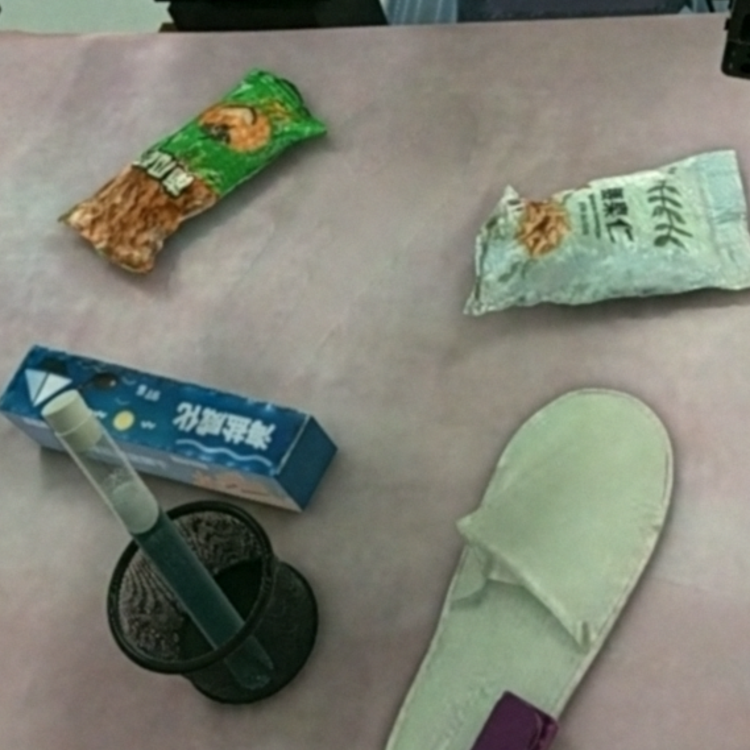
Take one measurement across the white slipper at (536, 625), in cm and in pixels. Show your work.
Physical span ≈ 9.3 cm
Endpoints: (452, 582), (594, 656)
Span in pixels = √((594 − 452)² + (656 − 582)²) = 160 px
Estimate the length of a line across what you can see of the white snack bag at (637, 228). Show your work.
Physical span ≈ 18.9 cm
Endpoints: (474, 246), (747, 217)
Span in pixels = √((747 − 474)² + (246 − 217)²) = 275 px
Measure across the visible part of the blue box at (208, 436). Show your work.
Physical span ≈ 21.5 cm
Endpoints: (8, 386), (327, 467)
Span in pixels = √((327 − 8)² + (467 − 386)²) = 329 px
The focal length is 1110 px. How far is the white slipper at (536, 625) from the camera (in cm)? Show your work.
Depth = focal length × physical span ÷ span in pixels = 1110 × 9.3 ÷ 160 = 64.5 cm
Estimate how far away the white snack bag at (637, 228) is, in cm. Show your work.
Depth = focal length × physical span ÷ span in pixels = 1110 × 18.9 ÷ 275 = 76.3 cm
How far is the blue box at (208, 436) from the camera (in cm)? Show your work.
Depth = focal length × physical span ÷ span in pixels = 1110 × 21.5 ÷ 329 = 72.5 cm
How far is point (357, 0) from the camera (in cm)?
108.5
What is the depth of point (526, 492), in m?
0.65
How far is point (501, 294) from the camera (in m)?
0.73
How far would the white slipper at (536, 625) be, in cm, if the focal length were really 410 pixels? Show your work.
Depth = focal length × physical span ÷ span in pixels = 410 × 9.3 ÷ 160 = 23.8 cm
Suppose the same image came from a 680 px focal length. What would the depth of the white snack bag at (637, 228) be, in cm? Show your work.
Depth = focal length × physical span ÷ span in pixels = 680 × 18.9 ÷ 275 = 46.7 cm
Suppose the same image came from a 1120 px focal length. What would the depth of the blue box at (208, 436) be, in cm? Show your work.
Depth = focal length × physical span ÷ span in pixels = 1120 × 21.5 ÷ 329 = 73.2 cm
